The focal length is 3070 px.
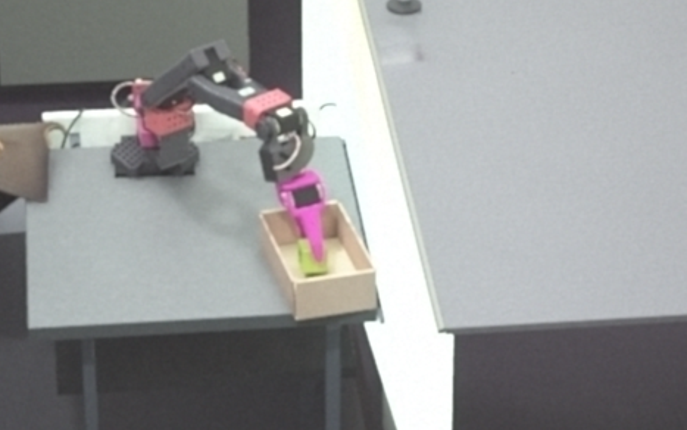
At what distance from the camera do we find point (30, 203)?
375.6cm

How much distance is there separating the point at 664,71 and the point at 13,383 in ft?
3.719

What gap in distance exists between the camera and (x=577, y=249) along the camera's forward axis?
3.162m

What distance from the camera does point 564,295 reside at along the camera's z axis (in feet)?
10.119

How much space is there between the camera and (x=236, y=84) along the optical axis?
11.980 feet

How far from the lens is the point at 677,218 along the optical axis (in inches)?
126.60

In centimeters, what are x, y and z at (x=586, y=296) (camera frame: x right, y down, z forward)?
(24.4, 8.2, 308.2)

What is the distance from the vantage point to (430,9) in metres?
3.640

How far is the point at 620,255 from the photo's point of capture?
10.339 ft

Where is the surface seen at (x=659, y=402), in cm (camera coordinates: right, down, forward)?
(48.7, 28.9, 471.5)

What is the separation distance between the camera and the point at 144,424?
167.76 inches

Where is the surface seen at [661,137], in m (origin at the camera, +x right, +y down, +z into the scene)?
(0.349, -0.085, 3.368)

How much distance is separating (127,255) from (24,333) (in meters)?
0.542

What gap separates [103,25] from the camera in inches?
215.72
